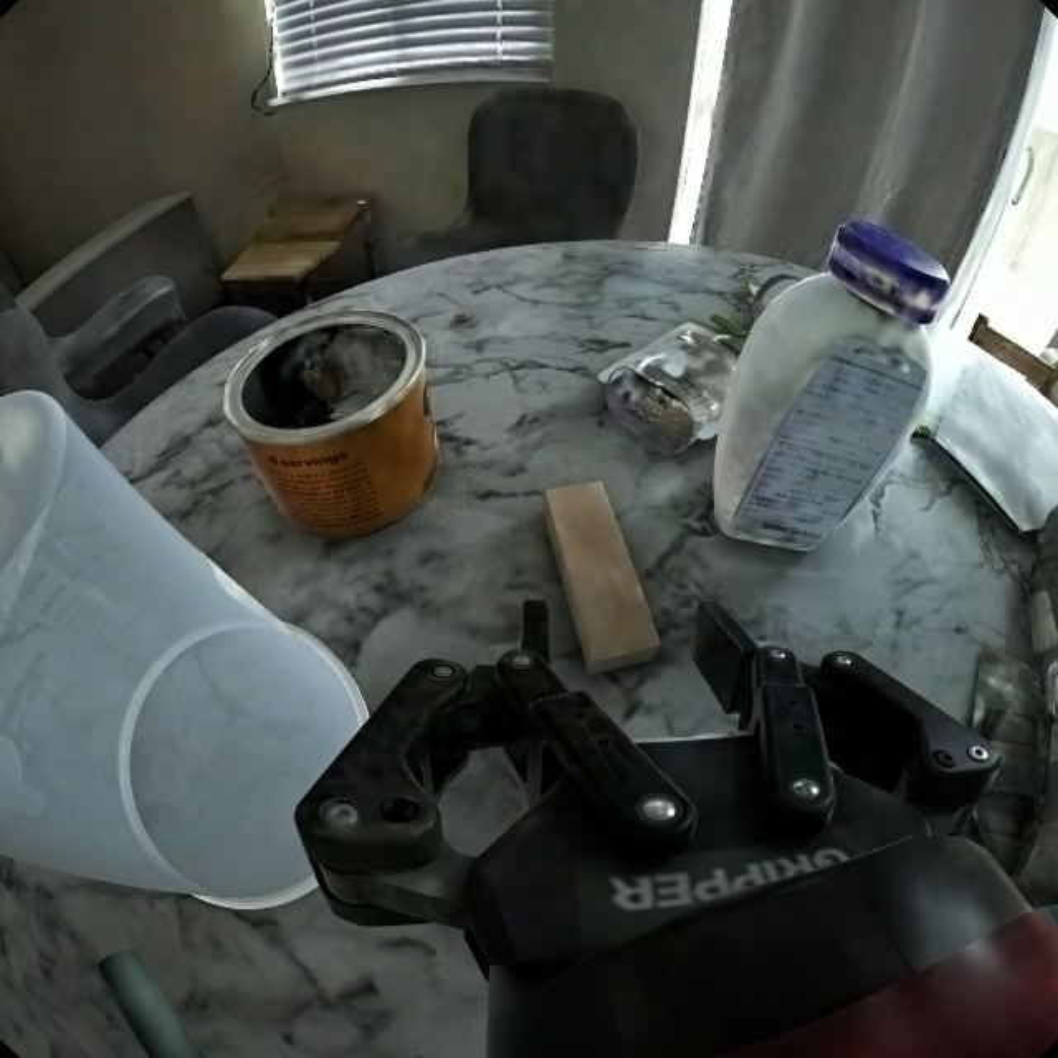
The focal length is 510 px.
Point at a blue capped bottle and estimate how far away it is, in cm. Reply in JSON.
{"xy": [830, 362], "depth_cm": 12.9}
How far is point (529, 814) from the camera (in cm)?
7.5
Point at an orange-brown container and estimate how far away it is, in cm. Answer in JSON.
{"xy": [338, 402], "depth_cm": 22.1}
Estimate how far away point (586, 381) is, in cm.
27.2
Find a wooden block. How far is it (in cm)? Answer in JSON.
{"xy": [577, 513], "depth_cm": 20.0}
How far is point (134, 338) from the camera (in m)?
0.858
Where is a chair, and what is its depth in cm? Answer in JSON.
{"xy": [128, 324], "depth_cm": 93.5}
